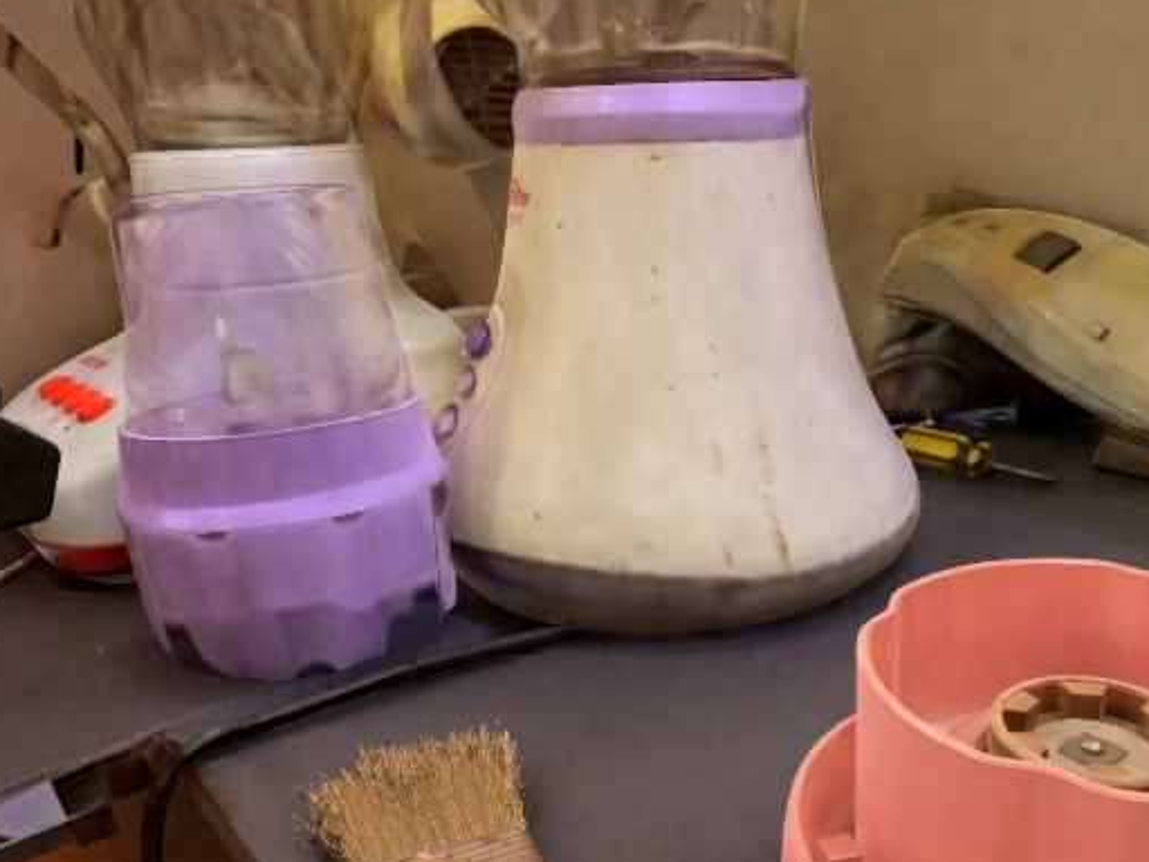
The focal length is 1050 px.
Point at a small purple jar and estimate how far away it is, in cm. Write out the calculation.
Pixel: (324, 512)
Edge pixels: (130, 559), (441, 522)
Apparent size = sqrt((441 - 130)**2 + (559 - 522)**2) = 313 px
Real size ~ 10.4 cm
Depth = focal length * real size / apparent size = 1050 * 10.4 / 313 = 34.9 cm
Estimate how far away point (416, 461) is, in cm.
35.3
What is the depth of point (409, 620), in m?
0.37
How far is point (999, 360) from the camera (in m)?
0.57
